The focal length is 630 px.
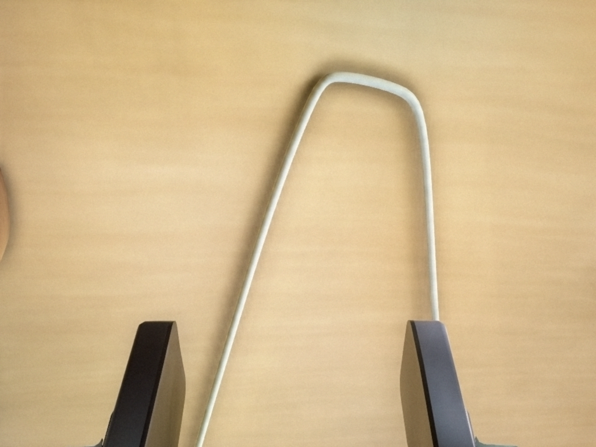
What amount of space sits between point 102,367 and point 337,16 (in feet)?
0.38

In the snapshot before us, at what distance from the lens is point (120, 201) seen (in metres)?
0.15

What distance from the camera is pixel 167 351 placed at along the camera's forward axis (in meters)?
0.11

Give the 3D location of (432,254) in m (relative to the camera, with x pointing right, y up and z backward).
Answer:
(0.036, -0.008, -0.170)

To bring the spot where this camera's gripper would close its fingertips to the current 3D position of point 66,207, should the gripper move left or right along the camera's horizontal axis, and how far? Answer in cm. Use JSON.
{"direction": "left", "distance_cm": 5.4}

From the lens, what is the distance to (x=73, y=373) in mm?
178

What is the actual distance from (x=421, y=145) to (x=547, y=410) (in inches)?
4.96

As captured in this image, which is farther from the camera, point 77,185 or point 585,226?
point 585,226

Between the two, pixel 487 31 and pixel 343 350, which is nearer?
pixel 487 31

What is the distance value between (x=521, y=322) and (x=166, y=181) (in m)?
0.12

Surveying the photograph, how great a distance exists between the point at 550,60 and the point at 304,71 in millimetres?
58

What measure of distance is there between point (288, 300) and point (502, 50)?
0.278 ft

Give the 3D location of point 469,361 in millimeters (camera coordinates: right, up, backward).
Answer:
(55, -44, -202)

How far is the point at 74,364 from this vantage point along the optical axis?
17.6cm

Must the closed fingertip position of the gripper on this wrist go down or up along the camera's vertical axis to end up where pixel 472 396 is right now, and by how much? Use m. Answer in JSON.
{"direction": "down", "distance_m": 0.033}

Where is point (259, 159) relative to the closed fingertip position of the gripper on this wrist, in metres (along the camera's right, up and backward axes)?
(-0.008, 0.040, -0.020)

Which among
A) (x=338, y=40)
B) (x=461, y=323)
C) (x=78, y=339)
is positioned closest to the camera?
(x=338, y=40)

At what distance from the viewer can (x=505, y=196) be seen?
0.17 metres

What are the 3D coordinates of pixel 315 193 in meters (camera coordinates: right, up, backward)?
(0.004, 0.007, -0.158)

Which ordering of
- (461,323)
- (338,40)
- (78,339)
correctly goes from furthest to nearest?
(461,323)
(78,339)
(338,40)

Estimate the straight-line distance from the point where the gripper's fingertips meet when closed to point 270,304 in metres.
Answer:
0.05

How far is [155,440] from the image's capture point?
105mm

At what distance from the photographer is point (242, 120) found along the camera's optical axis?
5.66 inches

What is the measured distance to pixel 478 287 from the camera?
18.5 centimetres

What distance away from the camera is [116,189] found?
5.84 inches
